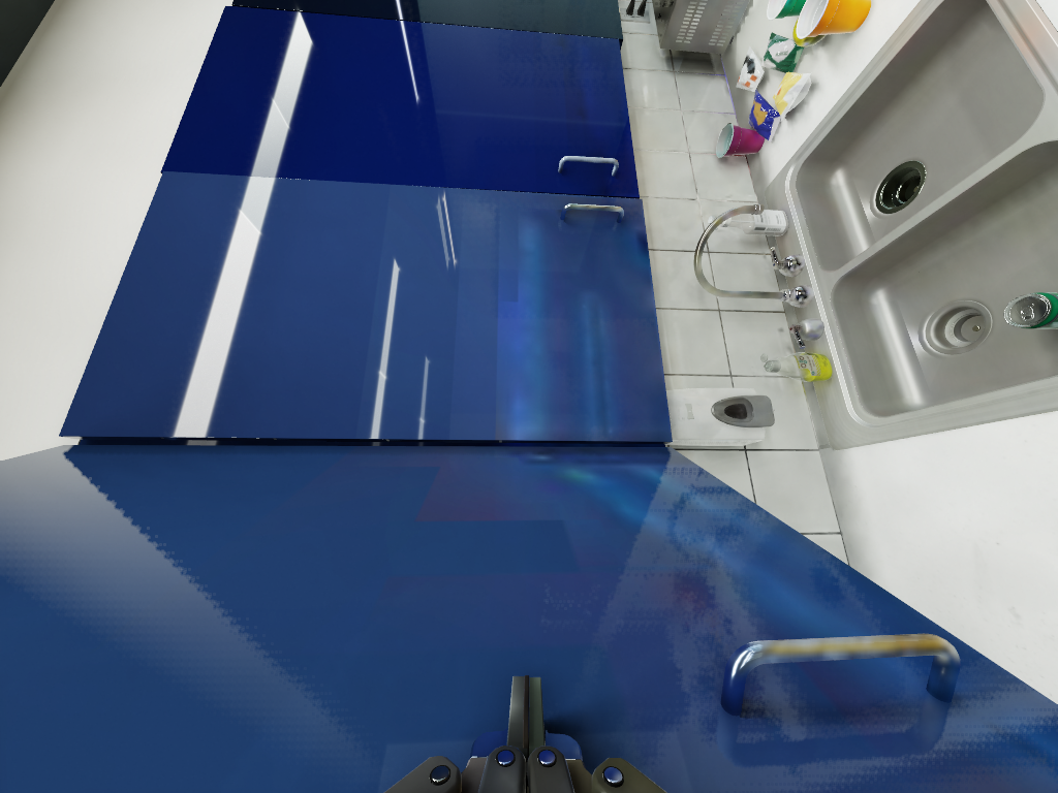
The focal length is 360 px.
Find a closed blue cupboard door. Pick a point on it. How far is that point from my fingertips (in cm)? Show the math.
Where the fingertips would meet: at (527, 699), depth ≈ 15.0 cm
Closed blue cupboard door: at (270, 266), depth ≈ 57.1 cm
Ahead = object depth − fingertip depth = 57.1 − 15.0 = 42.1 cm
Right of the fingertips ≈ -40.8 cm
Down from the fingertips ≈ -33.1 cm
Total distance = √(ahead² + right² + down²) = √(42.1² + (-40.8)² + (-33.1)²) = 67.3 cm
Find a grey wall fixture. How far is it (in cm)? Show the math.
Pixel: (753, 410)
Opposite edges: (710, 411), (773, 411)
Size in pixels = 773 − 710 = 63 px
True size ≈ 14.3 cm
Depth = focal length × true size / size in pixels = 360 × 14.3 / 63 = 81.7 cm
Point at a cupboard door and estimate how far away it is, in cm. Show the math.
Pixel: (546, 101)
Opposite edges: (192, 89), (627, 113)
Size in pixels = √((627 − 192)² + (113 − 89)²) = 436 px
True size ≈ 83.0 cm
Depth = focal length × true size / size in pixels = 360 × 83.0 / 436 = 68.5 cm
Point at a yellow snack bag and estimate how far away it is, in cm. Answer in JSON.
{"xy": [784, 94], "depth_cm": 100.0}
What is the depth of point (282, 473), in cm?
40.3
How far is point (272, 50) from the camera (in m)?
0.717
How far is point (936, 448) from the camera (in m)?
0.686
